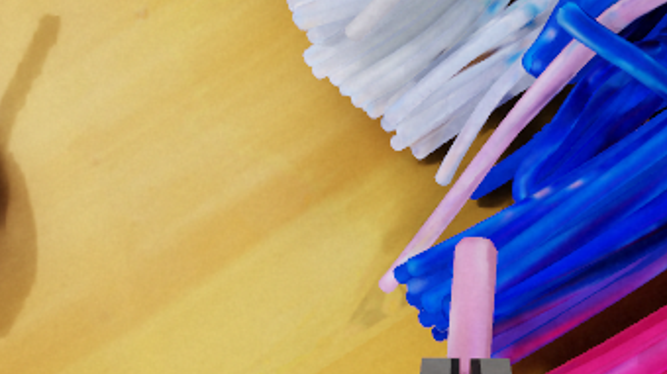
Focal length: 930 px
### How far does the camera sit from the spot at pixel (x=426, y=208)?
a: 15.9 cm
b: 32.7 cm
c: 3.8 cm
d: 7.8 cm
b: 32.7 cm

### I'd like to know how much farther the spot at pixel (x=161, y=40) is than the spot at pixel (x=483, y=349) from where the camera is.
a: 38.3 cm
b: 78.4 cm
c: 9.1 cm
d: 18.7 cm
d: 18.7 cm

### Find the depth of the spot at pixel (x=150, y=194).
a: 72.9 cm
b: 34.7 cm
b: 34.7 cm

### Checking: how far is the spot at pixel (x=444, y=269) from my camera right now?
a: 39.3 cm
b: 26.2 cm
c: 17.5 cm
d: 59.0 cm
b: 26.2 cm

